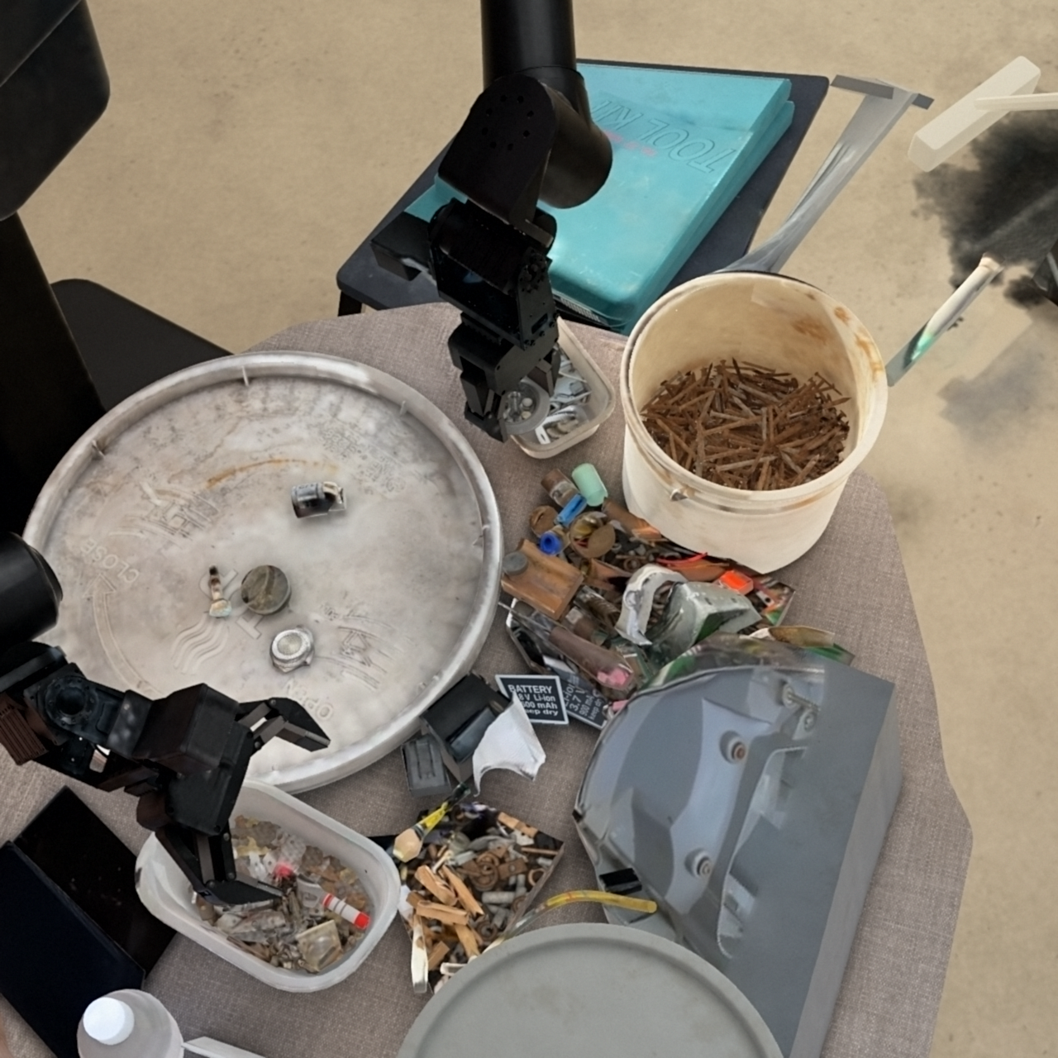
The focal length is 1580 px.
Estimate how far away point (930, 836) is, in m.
1.33
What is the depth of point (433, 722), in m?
1.34
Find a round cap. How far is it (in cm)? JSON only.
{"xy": [260, 588], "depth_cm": 139.9}
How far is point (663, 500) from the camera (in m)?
1.35
